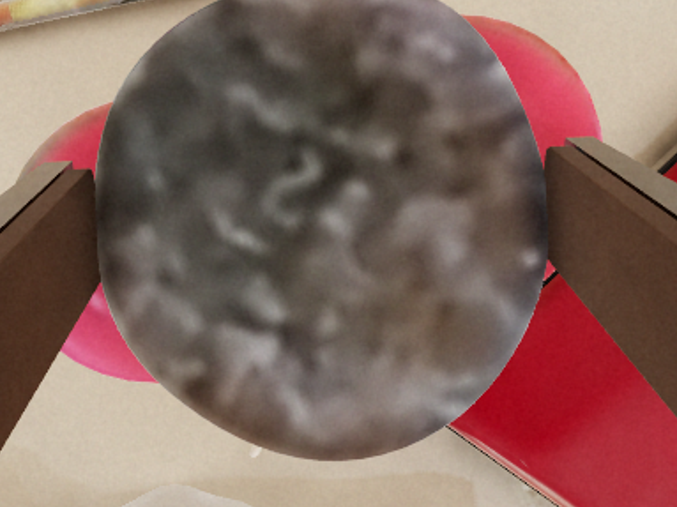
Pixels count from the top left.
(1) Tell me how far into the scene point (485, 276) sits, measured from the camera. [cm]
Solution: 8.2 centimeters
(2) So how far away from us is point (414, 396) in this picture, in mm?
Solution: 84 millimeters
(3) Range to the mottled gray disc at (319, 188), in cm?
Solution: 7.9 centimeters
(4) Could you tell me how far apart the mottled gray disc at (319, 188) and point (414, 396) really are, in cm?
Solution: 3.1 centimeters
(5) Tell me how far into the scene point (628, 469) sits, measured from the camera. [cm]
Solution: 19.2 centimeters
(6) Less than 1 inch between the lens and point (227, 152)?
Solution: nope
